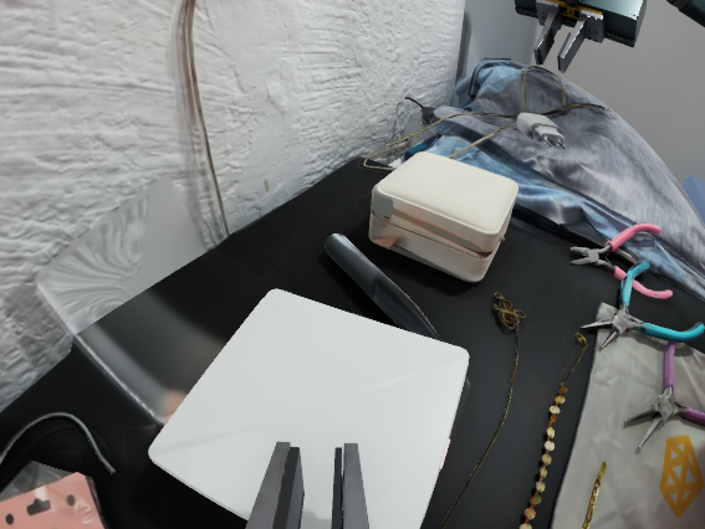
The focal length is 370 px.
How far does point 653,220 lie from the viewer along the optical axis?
287 mm

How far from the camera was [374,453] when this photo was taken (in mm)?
133

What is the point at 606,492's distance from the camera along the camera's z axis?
0.138 m

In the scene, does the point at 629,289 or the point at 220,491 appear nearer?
the point at 220,491

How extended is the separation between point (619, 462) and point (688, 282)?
0.219m

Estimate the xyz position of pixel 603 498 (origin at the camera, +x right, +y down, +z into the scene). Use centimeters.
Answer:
(13.2, 12.2, 13.6)

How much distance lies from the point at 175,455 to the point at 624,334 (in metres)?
0.291

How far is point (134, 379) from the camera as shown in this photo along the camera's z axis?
189 mm

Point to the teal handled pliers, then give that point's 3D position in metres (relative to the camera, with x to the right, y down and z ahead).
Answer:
(618, 328), at (0.191, 0.046, 0.217)

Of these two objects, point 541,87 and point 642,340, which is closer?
point 642,340

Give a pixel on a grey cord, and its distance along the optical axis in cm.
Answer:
(70, 416), 15.9 cm

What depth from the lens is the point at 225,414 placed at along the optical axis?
5.60 inches

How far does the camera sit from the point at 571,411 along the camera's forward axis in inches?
7.15

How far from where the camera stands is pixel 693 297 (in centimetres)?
24.5

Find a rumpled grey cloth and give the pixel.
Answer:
(608, 153)

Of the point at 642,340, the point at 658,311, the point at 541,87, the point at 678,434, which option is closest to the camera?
the point at 678,434

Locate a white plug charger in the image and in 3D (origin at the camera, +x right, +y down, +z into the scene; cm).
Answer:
[552, 134], at (22.9, -14.8, 36.5)

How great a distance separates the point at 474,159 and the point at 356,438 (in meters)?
0.330

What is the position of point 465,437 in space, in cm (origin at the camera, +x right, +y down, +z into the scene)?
(5.9, 9.0, 17.4)

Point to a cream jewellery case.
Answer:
(464, 221)

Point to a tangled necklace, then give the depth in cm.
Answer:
(504, 311), 23.4 cm

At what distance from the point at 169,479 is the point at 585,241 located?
36.0cm

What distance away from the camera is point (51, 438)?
149 mm
